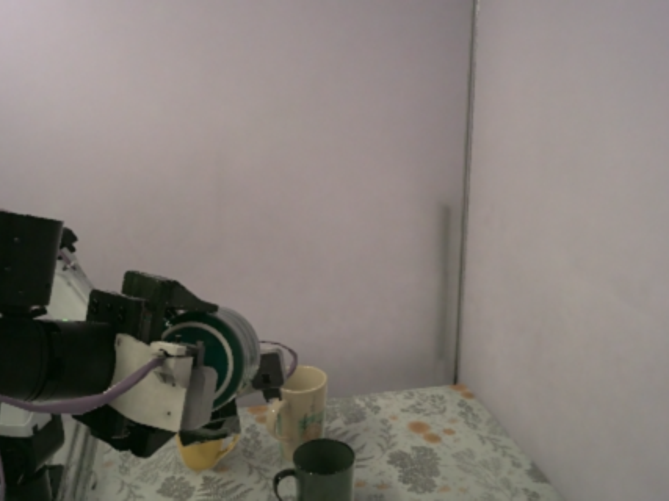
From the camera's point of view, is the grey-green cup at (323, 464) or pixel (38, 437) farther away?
The grey-green cup at (323, 464) sits farther back.
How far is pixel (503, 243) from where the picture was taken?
About 1170 mm from the camera.
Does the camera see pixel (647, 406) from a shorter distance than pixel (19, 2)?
yes
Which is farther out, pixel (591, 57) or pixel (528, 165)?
That would be pixel (528, 165).
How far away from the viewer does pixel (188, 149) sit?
About 1159 mm.
